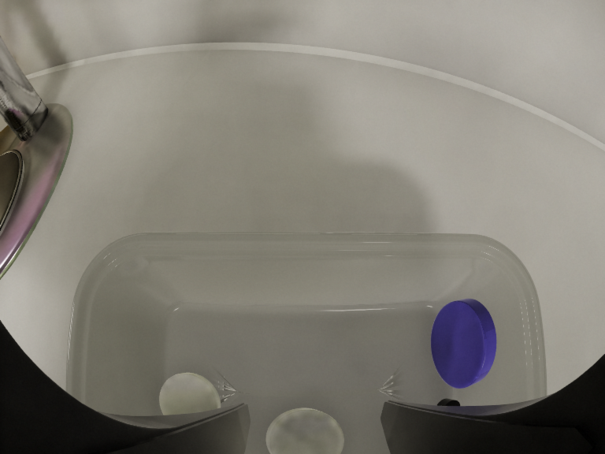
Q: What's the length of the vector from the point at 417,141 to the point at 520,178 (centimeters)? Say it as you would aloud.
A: Nine centimetres
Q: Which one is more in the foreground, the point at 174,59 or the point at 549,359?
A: The point at 549,359
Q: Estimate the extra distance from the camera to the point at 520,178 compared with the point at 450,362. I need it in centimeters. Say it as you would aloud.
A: Seven centimetres
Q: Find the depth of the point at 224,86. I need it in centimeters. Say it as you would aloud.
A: Twenty centimetres
